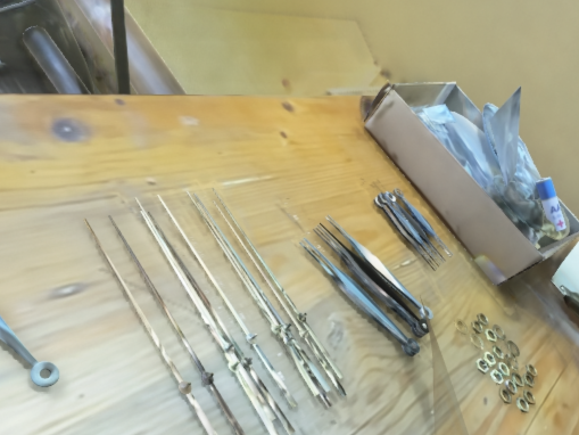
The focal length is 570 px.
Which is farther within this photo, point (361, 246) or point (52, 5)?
point (52, 5)

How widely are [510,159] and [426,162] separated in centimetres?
7.3

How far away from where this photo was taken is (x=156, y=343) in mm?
259

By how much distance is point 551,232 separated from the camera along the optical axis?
0.51 meters

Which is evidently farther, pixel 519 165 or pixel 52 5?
pixel 52 5

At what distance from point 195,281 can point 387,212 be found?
7.89 inches

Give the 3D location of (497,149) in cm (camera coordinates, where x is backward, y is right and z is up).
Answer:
(-47.3, 17.6, 5.7)

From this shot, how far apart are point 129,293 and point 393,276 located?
0.19 m

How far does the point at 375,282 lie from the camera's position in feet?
1.21

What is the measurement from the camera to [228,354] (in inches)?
10.90

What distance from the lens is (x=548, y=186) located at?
51.4 cm

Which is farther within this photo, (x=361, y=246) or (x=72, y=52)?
(x=72, y=52)

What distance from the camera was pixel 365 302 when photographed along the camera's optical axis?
1.161 feet

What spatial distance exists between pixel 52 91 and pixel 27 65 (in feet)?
0.20

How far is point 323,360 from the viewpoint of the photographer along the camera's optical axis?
0.31 meters

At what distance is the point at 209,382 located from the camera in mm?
261

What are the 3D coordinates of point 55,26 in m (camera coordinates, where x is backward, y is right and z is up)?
(-1.109, -0.447, 0.364)
